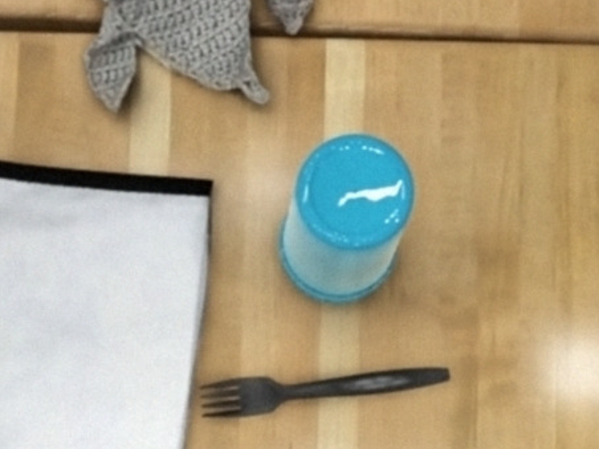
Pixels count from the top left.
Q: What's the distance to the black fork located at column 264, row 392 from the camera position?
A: ~37.4 cm
